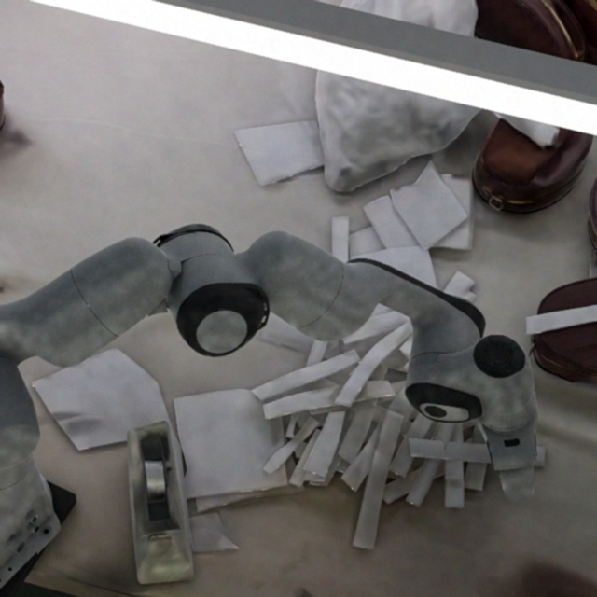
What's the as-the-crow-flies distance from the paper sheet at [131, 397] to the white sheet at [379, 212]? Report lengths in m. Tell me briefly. approx 0.52 metres
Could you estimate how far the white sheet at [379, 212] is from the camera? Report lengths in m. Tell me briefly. 3.36 metres from the camera.
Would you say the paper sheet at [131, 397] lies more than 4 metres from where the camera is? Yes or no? no
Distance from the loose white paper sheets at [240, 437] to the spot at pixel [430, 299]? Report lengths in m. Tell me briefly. ~0.38 metres
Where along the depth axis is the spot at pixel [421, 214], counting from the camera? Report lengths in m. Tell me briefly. Estimated at 3.35 metres.
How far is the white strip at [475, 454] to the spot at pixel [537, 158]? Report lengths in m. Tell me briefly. Around 0.54 metres.
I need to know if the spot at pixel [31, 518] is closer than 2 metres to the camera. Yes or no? no
